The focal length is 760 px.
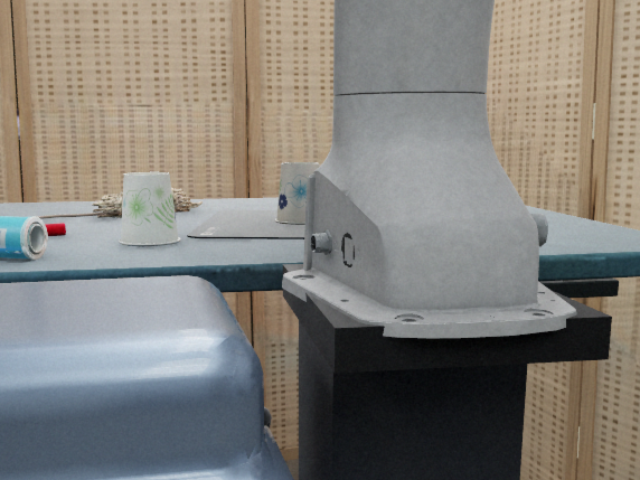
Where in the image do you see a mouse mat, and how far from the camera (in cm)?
(222, 219), 110.2 cm

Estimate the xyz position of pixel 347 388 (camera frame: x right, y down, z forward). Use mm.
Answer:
(18, 102, 520)

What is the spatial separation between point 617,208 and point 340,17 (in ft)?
3.36

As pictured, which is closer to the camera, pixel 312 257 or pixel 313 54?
pixel 312 257

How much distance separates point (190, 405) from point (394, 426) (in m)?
0.19

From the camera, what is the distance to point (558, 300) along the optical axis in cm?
49.6

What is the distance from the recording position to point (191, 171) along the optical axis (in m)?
1.70

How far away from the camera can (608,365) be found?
1.46 meters

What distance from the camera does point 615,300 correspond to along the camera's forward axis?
4.697ft

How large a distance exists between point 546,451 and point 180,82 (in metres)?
1.11

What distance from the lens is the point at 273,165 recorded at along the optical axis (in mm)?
1742

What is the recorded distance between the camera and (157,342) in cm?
39.4

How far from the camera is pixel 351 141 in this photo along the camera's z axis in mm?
532

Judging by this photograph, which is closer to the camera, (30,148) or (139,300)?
(139,300)

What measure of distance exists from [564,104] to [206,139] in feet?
2.44

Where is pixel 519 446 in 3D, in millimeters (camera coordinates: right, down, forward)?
(143, 150, 553)

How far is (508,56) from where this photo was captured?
167.0 centimetres

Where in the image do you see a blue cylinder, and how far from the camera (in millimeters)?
[3,237], 770 millimeters
